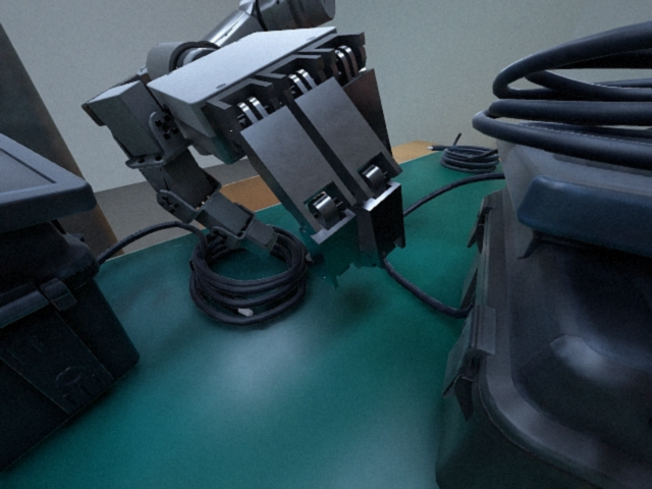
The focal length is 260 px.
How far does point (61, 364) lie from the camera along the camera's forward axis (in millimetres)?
122

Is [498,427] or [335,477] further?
[335,477]

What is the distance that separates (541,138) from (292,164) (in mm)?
91

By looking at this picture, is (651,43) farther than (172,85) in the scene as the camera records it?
No

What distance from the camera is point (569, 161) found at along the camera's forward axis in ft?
0.270

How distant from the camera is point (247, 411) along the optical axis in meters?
0.142

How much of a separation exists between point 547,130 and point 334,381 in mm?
155

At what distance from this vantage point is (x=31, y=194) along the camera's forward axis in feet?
0.296

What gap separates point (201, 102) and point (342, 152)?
70mm

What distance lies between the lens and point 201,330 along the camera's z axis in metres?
0.185

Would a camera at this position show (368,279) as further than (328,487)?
Yes

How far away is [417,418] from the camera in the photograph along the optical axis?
0.458ft

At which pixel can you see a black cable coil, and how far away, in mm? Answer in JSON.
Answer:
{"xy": [204, 280], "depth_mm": 200}

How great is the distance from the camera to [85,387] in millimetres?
133

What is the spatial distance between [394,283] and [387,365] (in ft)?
0.257

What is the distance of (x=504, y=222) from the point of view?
139 mm

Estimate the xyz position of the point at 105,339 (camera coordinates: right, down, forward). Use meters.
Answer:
(-0.119, 0.051, 0.139)

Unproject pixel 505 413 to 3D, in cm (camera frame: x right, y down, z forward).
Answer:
(4.6, 4.3, 6.5)
